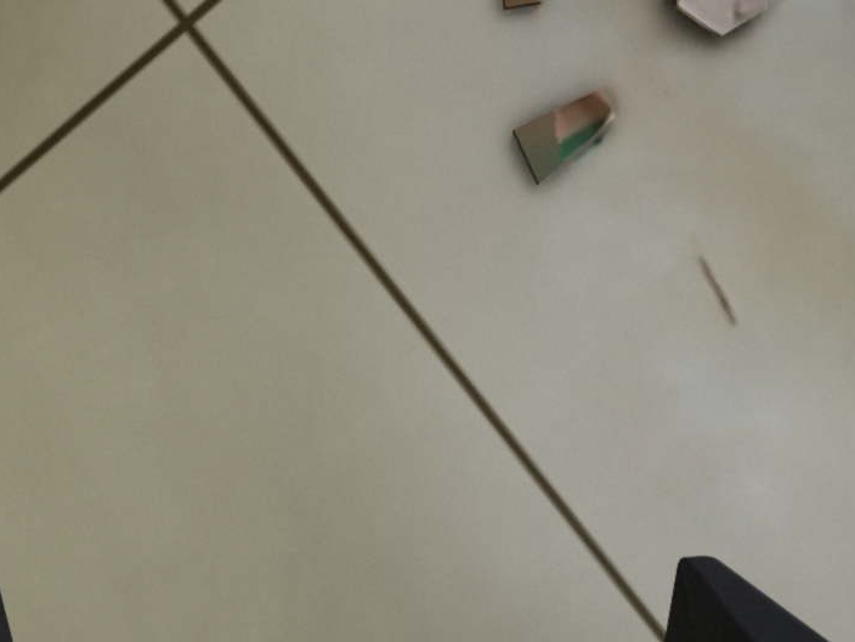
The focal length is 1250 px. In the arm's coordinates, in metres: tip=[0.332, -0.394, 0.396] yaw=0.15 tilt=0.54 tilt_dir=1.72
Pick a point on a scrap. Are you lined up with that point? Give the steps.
Scrap: at (565, 134)
Where the gripper would land: (341, 402)
Gap right in the image ≈ 0.086 m
Gap up in the image ≈ 0.097 m
Image right, in the arm's axes = (cos(yaw), sin(yaw)) = (cos(0.15), sin(0.15)) = (0.989, 0.149)
Image up, in the arm's axes = (-sin(yaw), cos(yaw)) = (-0.149, 0.989)
Move = gap right × image right + gap up × image up = 0.086 × (0.989, 0.149) + 0.097 × (-0.149, 0.989) = (0.071, 0.109) m
Goal = tip + move = (0.332, -0.394) + (0.071, 0.109) = (0.403, -0.285) m
Length of the move = √(0.071² + 0.109²) = 0.130 m
Lined up (within 0.02 m)? 0.130 ≥ 0.02, so no
